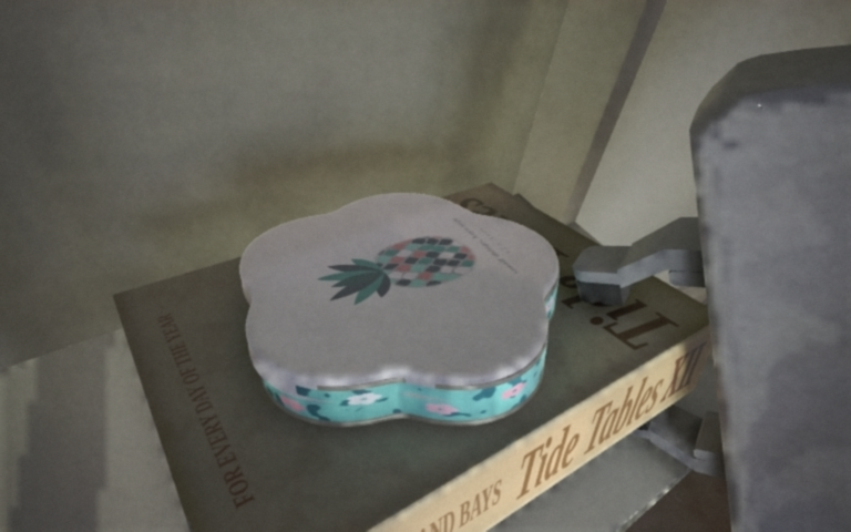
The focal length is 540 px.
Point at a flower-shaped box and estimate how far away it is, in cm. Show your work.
Position in the image: (427, 309)
Edge pixels: (248, 311), (558, 273)
Span in the image = √((558 - 248)² + (311 - 273)²) = 312 px
Actual span ≈ 10.4 cm
Depth = focal length × actual span / span in the image = 540 × 10.4 / 312 = 18.0 cm
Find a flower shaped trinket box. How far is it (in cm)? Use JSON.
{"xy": [373, 408], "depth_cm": 15.3}
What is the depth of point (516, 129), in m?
0.358
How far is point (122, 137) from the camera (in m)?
0.241
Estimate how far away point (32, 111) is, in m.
0.216
